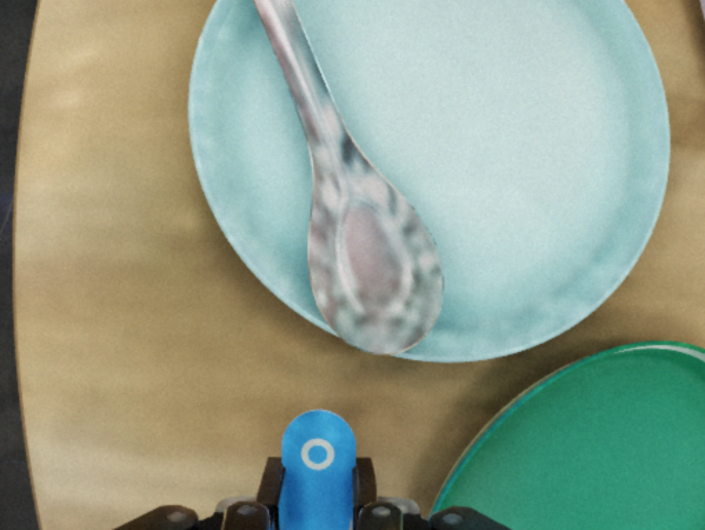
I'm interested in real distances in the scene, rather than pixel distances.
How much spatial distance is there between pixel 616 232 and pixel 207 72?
171mm

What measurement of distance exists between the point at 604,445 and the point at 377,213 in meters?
0.141

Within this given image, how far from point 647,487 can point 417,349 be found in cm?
14.1

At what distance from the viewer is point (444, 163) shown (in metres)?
0.192

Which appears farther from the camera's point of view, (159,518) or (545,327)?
(545,327)

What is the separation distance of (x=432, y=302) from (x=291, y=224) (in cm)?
6.0

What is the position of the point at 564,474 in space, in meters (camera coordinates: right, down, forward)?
(0.092, 0.090, 0.198)

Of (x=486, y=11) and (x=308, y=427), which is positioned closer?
(x=308, y=427)

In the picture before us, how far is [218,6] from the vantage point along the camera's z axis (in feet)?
0.550

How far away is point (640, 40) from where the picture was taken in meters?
0.178

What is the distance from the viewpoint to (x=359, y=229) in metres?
0.185

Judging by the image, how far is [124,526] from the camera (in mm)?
109

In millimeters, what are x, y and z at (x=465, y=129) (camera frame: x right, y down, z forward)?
(44, -52, 192)

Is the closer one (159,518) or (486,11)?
(159,518)

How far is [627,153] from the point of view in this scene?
0.641 feet

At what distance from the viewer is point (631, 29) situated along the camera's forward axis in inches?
7.06

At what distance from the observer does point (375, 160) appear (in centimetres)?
19.0

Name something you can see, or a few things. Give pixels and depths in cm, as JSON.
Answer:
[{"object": "silver utensil", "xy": [373, 273], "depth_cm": 18.1}]
